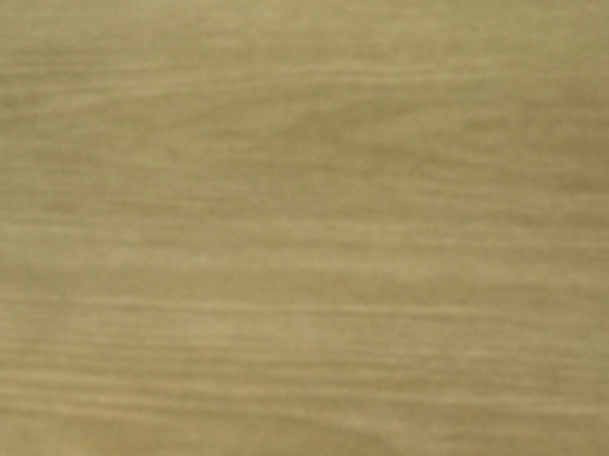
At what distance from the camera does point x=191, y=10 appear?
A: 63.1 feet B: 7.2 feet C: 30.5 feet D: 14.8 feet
B
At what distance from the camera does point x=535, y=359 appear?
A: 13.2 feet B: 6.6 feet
B
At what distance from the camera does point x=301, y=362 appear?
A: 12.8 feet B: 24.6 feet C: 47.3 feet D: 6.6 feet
D
